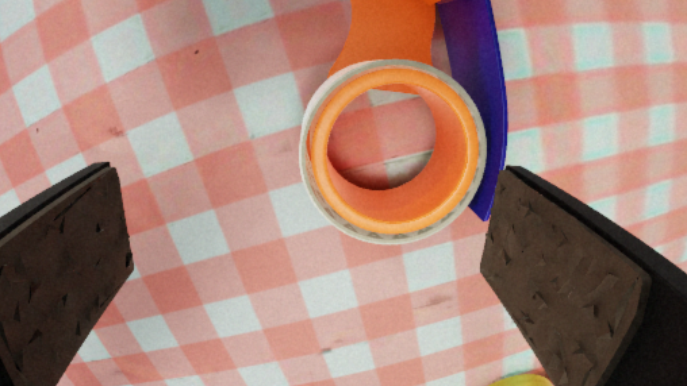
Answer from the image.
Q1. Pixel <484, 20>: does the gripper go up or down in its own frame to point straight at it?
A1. up

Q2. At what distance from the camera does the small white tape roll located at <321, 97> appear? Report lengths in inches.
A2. 5.7

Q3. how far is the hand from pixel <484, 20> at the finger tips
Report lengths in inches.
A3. 4.5

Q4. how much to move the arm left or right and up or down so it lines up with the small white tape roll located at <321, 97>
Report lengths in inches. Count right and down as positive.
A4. [0.2, -0.7]

